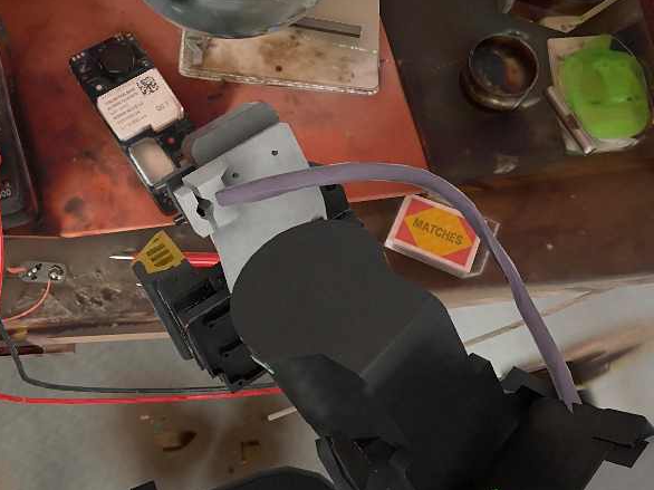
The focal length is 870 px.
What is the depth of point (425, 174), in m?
0.325
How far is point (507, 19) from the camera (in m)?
0.559
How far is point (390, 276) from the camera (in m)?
0.279
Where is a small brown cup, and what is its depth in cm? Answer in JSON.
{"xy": [505, 65], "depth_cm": 53.0}
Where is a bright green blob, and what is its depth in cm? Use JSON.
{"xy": [604, 106], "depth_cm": 52.6}
